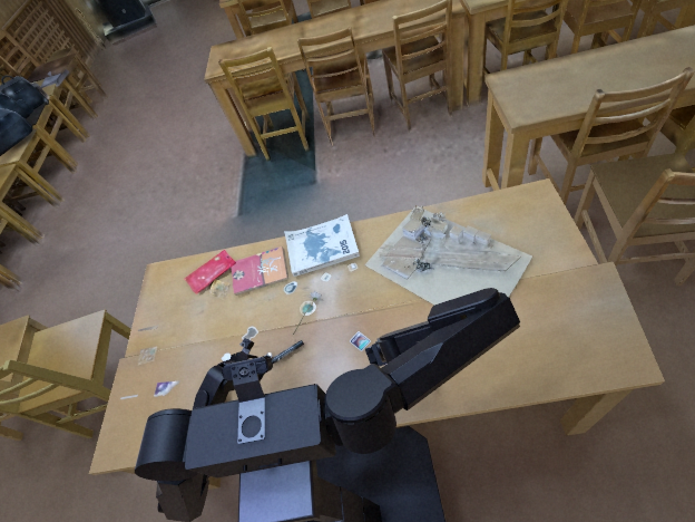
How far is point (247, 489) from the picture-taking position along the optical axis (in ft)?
2.682

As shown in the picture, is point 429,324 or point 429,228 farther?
point 429,228

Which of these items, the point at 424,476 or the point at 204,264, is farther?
the point at 204,264

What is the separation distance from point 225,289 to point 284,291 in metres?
0.263

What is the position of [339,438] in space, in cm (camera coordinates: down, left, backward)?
(34.5, 1.6, -79.0)

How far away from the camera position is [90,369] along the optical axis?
1920 millimetres

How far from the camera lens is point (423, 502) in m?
1.524

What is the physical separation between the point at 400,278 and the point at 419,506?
85.5 cm

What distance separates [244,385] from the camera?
788mm

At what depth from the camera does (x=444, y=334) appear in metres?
0.859

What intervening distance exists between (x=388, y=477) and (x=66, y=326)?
5.806 ft

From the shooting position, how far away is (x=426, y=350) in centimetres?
82.7

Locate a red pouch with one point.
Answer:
(197, 281)

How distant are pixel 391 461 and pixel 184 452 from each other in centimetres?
105.8

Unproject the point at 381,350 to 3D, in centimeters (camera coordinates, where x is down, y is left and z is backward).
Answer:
(23.0, -8.7, -104.1)

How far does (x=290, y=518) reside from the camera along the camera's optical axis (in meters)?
0.772

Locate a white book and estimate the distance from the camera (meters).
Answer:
(341, 243), 1.640 meters

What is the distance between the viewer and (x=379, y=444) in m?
0.766

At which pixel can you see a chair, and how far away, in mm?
(55,384), 1715 mm
